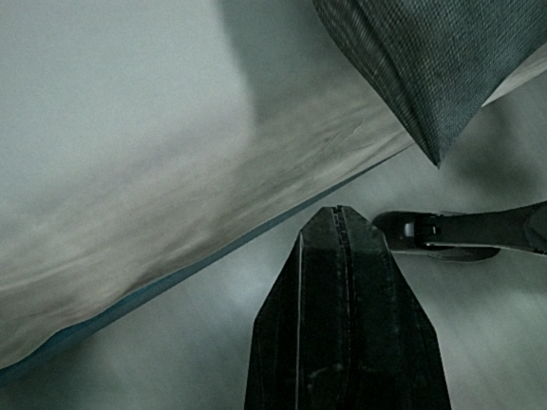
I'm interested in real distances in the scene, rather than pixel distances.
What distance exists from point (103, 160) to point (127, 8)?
7.2 cm

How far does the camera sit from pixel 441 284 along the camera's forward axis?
705mm

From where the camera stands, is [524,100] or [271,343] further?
[524,100]

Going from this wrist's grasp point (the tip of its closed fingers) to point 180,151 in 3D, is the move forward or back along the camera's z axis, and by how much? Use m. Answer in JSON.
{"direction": "forward", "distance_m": 0.106}

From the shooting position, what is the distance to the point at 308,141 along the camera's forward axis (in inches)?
11.37

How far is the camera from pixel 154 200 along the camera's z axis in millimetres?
245

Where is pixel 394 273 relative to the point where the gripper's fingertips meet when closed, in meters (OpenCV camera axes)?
(0.008, 0.012, -0.026)

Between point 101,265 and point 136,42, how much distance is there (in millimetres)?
120

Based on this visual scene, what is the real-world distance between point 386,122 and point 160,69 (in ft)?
0.579

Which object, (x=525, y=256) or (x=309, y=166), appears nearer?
(x=309, y=166)

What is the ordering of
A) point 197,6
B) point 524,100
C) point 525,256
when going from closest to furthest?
point 197,6 < point 525,256 < point 524,100

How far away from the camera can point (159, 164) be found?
0.745 feet

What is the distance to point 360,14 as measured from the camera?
15.9 cm

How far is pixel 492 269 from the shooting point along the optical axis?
0.726 m

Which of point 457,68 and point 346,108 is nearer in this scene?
point 457,68

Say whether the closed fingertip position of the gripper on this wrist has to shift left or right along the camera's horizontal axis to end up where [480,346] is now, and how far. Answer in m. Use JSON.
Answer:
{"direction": "right", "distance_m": 0.284}

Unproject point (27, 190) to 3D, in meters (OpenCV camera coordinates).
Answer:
(-0.102, -0.006, 0.206)

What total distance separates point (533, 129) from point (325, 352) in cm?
84.8

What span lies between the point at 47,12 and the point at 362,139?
0.688ft

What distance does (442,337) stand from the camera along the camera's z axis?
68.8 centimetres

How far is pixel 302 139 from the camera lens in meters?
0.283

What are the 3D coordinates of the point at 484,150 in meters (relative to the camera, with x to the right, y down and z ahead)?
(0.338, -0.087, 0.769)

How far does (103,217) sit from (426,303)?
1.870ft

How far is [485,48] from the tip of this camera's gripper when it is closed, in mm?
64

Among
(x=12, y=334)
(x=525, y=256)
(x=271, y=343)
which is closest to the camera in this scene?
(x=271, y=343)

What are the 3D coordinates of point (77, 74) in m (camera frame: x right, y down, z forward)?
(-0.086, -0.057, 0.216)

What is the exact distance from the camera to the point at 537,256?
74.5cm
